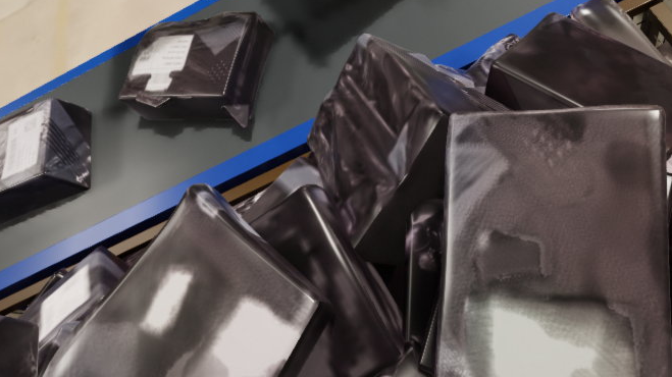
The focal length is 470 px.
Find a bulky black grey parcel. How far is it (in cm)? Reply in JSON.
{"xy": [213, 81], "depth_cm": 100.8}
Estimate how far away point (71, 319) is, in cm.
82.2
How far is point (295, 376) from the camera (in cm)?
52.7
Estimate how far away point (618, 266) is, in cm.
42.4
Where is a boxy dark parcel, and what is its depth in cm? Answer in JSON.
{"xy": [584, 232], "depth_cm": 44.2}
